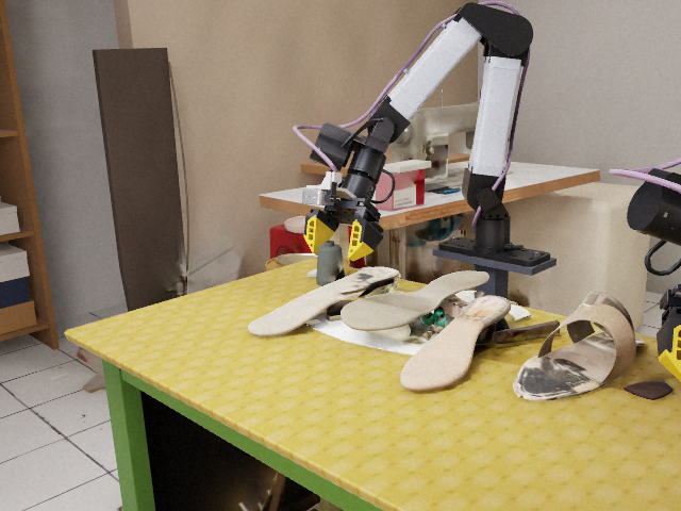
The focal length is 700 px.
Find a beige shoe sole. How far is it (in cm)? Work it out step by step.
Location: (292, 316)
Opposite edges: (247, 330), (400, 272)
Size in the image = √((400 − 247)² + (330 − 272)²) = 164 px
Real size ≈ 24.7 cm
Distance from the camera = focal length × real size ÷ size in the image = 700 × 24.7 ÷ 164 = 105.4 cm
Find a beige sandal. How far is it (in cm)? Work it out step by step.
Location: (555, 380)
Opposite edges: (552, 333), (605, 383)
Size in the image = √((605 − 552)² + (383 − 333)²) = 73 px
Real size ≈ 8.1 cm
Distance from the camera = focal length × real size ÷ size in the image = 700 × 8.1 ÷ 73 = 77.7 cm
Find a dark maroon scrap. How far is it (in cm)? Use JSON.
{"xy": [644, 388], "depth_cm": 76.5}
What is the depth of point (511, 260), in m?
1.194
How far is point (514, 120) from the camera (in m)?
1.205
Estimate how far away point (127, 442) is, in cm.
104.5
